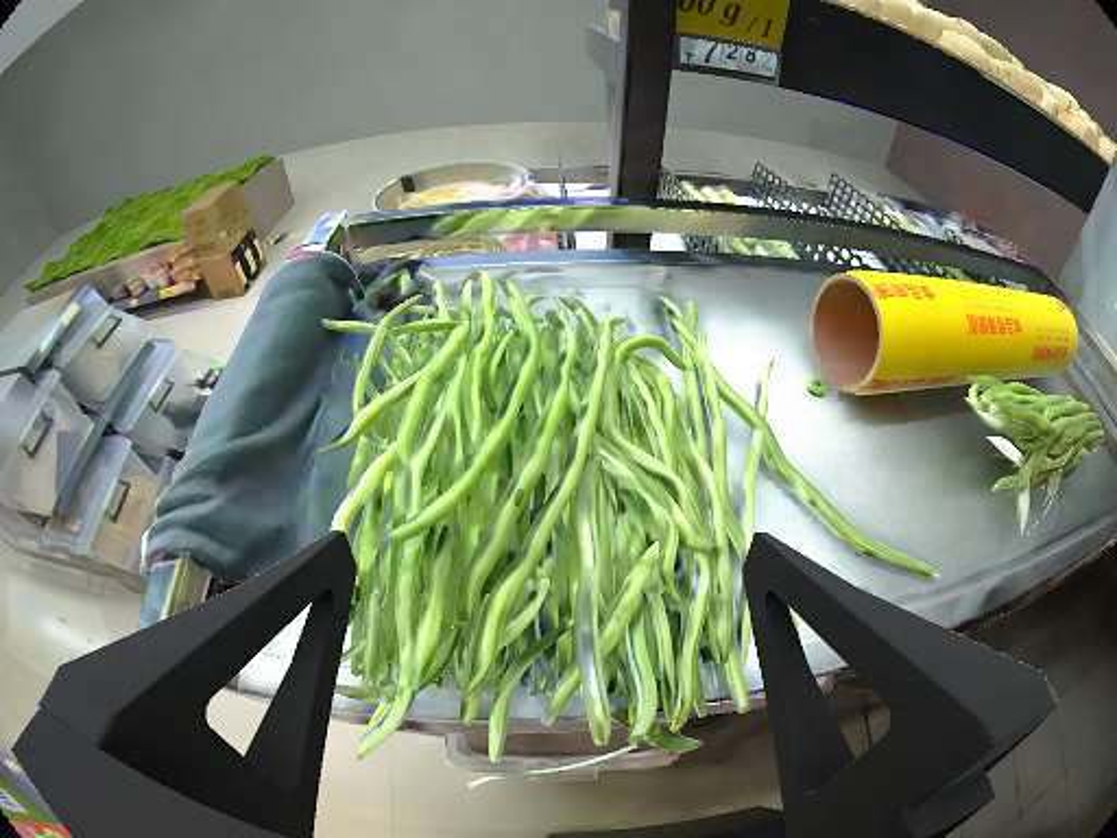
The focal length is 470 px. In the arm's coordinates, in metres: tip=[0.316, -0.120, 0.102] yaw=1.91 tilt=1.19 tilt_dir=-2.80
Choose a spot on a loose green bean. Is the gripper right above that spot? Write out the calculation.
Loose green bean: at (592, 638)
Spot straight below the gripper: (551, 637)
Error right in the image ≈ 0.016 m
Error up in the image ≈ -0.002 m
Image right, in the arm's axes = (cos(yaw), sin(yaw)) = (cos(1.91), sin(1.91)) = (-0.333, 0.943)
Image up, in the arm's axes = (-sin(yaw), cos(yaw)) = (-0.943, -0.333)
Move = error right × image right + error up × image up = 0.016 × (-0.333, 0.943) + (-0.002) × (-0.943, -0.333) = (-0.003, 0.016) m
Goal = tip + move = (0.316, -0.120) + (-0.003, 0.016) = (0.313, -0.104) m
Length of the move = √((-0.003)² + 0.016²) = 0.016 m
Lined up (within 0.02 m)? 0.016 < 0.02, so yes
